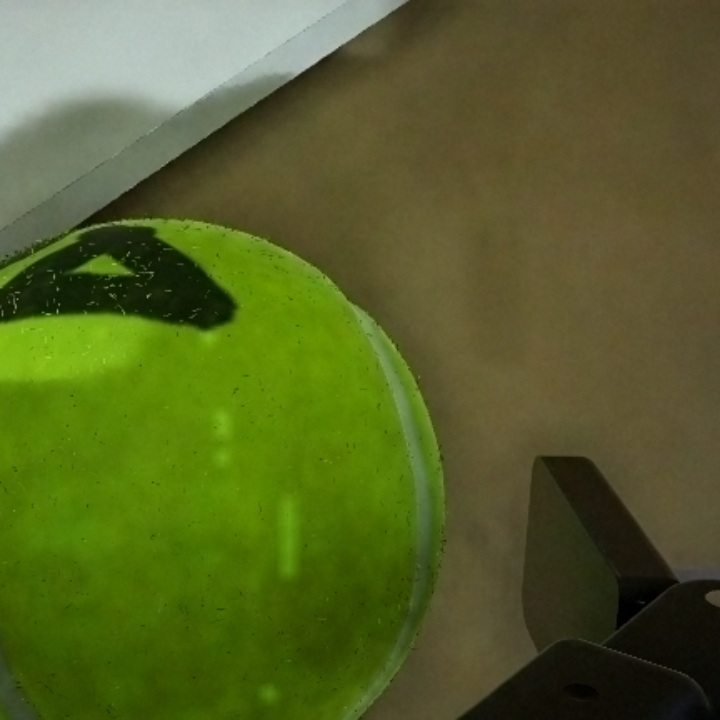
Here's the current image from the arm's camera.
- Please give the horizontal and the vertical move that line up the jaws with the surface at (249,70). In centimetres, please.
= 1.0 to the right, 5.4 up
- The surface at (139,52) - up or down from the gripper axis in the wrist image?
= up
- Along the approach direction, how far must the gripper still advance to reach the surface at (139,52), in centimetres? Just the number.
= 3.1
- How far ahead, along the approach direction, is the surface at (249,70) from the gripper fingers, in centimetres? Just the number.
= 3.0
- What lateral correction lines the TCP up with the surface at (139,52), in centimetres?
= 0.6 to the left
